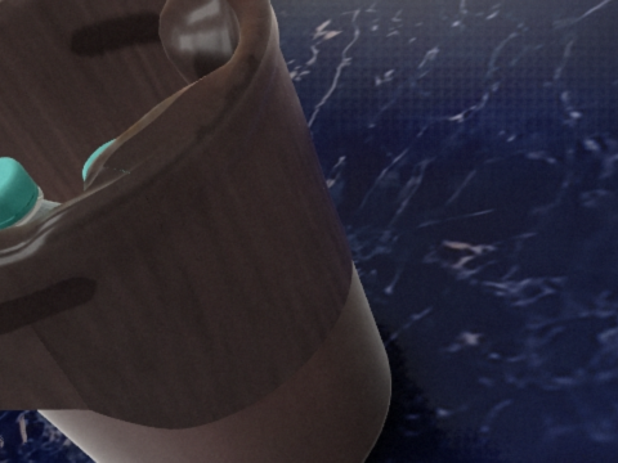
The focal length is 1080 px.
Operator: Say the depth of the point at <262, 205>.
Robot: 43.8 centimetres
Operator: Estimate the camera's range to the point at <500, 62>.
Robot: 77.2 centimetres
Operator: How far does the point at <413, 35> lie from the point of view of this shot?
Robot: 83.5 centimetres
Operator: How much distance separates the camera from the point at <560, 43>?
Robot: 76.3 centimetres
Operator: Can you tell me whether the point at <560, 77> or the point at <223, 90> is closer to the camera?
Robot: The point at <223, 90>
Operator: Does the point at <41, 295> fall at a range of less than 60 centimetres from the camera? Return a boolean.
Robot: True
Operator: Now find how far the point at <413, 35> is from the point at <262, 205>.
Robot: 43.4 centimetres
